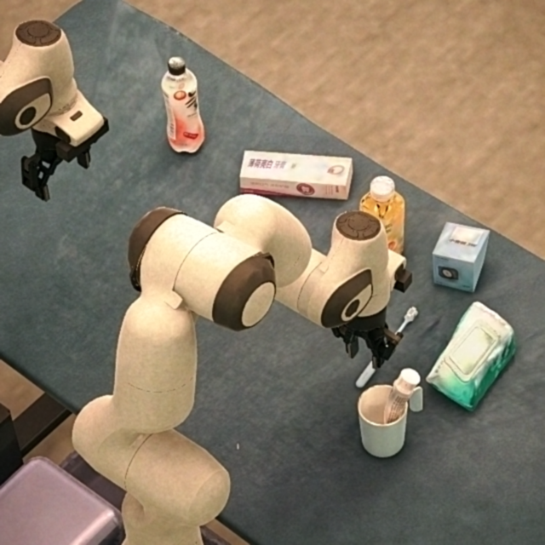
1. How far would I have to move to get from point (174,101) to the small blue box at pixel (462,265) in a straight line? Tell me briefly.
Roughly 0.60 m in a straight line.
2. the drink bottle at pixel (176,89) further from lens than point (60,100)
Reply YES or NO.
YES
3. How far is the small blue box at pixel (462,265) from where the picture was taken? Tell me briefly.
I'd estimate 3.49 m.
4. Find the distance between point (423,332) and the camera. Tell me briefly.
It's about 3.50 m away.
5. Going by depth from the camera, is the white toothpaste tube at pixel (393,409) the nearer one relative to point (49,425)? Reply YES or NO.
YES
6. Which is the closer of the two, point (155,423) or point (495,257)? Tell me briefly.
Point (155,423) is the nearer one.
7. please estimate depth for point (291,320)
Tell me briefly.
Depth: 3.53 m.
